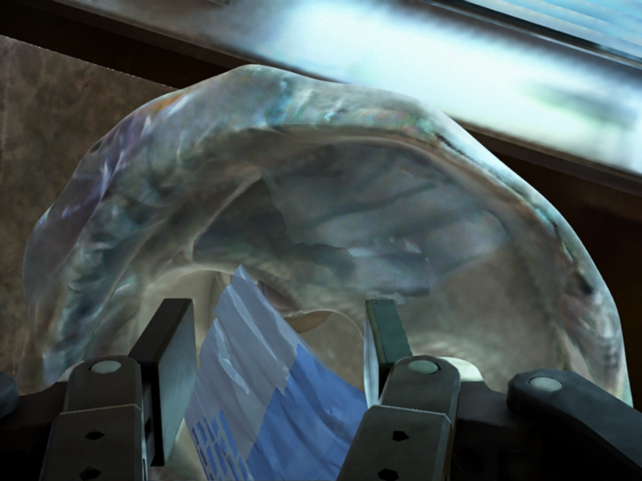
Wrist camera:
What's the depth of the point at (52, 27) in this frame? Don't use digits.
one thousand fifty-four millimetres
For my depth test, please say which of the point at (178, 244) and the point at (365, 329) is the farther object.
the point at (178, 244)
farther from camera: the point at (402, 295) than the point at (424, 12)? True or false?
false
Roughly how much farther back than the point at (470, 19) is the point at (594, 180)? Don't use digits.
five hundred one millimetres
